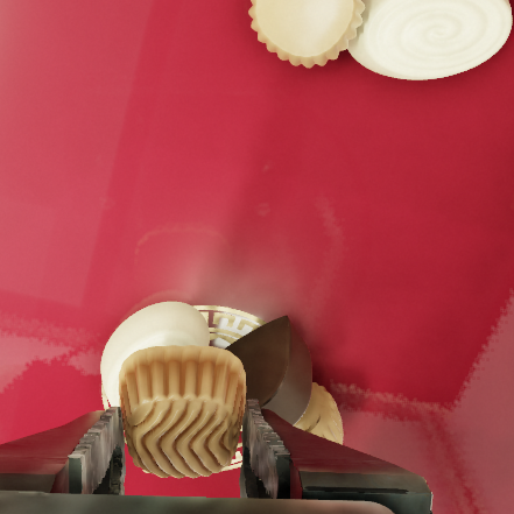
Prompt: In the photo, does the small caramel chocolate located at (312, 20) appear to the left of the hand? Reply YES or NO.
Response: NO

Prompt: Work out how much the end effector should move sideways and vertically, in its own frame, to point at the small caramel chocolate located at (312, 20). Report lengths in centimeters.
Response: right: 2.9 / up: 9.7

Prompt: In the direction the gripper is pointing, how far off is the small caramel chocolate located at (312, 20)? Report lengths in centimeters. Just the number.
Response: 1.3

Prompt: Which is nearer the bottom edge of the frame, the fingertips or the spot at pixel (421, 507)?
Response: the spot at pixel (421, 507)

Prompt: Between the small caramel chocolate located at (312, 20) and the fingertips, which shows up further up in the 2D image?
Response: the small caramel chocolate located at (312, 20)

